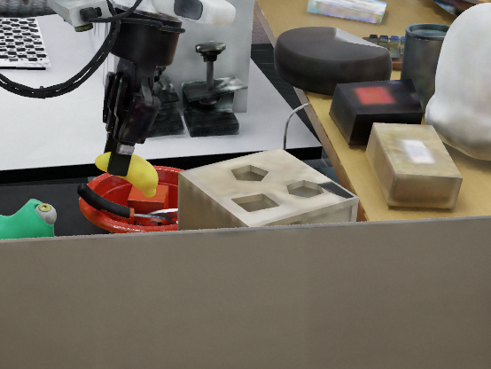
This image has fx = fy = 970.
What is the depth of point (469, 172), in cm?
133.2
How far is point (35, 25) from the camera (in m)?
2.216
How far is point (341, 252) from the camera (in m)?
0.445
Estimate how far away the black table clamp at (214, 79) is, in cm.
169.5
